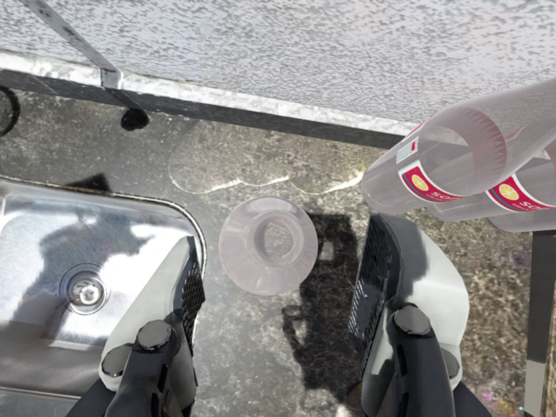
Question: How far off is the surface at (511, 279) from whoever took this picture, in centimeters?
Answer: 48.5

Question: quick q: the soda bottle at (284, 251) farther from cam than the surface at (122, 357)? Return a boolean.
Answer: true

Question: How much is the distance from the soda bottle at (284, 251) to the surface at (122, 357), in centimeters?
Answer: 39.0

